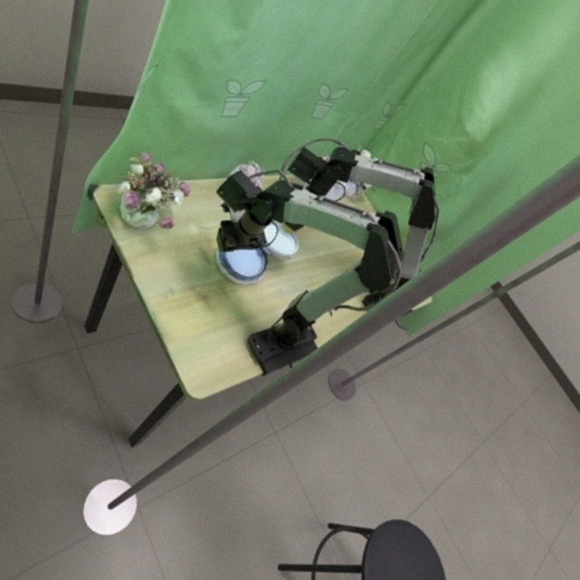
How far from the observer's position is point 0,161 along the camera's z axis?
5.872 ft

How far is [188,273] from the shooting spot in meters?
1.07

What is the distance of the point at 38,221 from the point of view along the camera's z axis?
173.9cm

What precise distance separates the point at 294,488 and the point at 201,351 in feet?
3.32

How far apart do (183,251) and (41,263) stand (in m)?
0.59

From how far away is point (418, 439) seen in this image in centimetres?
217.6

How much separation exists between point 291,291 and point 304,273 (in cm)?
9.4

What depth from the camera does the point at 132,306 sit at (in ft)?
5.76

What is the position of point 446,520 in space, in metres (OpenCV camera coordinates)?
(0.742, 1.094, 2.007)

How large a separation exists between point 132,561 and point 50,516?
0.29 m

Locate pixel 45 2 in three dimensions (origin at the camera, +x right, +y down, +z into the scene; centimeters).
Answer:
(-98.6, -116.2, 170.7)

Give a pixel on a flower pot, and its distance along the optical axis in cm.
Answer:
(136, 210), 101.0 cm

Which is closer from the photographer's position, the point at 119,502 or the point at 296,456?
the point at 119,502

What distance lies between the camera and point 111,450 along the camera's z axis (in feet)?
4.75

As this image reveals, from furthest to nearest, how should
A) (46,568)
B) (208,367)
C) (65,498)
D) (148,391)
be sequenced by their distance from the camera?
1. (148,391)
2. (65,498)
3. (46,568)
4. (208,367)

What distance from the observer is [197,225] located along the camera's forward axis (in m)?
1.17

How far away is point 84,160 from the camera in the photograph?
201.3 cm

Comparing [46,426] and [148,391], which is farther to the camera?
[148,391]
